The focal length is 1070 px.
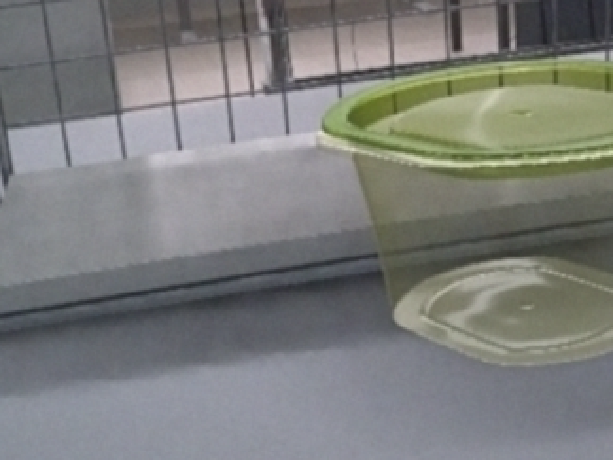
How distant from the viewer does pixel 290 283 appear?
0.341m

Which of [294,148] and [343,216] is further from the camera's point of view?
[294,148]

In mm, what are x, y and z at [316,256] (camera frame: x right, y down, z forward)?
(3, 8, 340)

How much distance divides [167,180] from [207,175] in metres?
0.016

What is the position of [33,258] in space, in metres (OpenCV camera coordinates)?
(-0.089, 0.009, 0.346)

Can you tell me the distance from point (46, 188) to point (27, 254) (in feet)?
0.283

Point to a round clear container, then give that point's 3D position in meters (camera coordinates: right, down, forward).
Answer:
[513,288], at (0.051, 0.014, 0.267)

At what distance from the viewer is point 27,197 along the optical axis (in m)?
0.421

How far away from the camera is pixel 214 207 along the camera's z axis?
0.379 meters

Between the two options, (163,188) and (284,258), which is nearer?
(284,258)

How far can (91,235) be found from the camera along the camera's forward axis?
36.3 centimetres

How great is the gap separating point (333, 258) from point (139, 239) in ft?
0.215

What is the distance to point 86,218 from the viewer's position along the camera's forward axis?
0.383 m

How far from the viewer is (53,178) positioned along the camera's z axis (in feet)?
1.463

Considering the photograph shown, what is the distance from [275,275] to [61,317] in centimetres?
6.8

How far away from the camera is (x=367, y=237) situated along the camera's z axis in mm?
341

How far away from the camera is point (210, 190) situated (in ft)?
1.319

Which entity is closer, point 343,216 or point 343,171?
point 343,216
